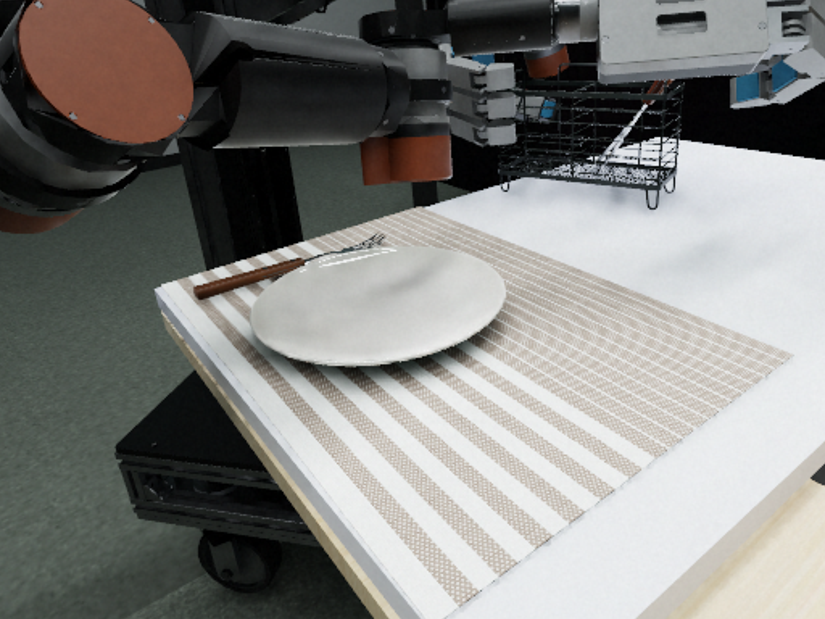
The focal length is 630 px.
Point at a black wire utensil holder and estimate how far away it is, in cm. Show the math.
Position in the image: (646, 171)
Opposite edges: (519, 123), (678, 142)
Apparent size = √((678 − 519)² + (142 − 123)²) = 160 px
Actual size ≈ 20.3 cm
Distance = focal length × actual size / apparent size = 630 × 20.3 / 160 = 79.9 cm
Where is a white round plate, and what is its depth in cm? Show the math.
Position in the image: (327, 328)
Opposite edges: (249, 322), (505, 290)
Apparent size = √((505 − 249)² + (322 − 290)²) = 258 px
Actual size ≈ 19.9 cm
Distance = focal length × actual size / apparent size = 630 × 19.9 / 258 = 48.6 cm
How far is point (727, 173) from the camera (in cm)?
81.7
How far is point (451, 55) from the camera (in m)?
0.753
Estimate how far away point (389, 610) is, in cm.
29.6
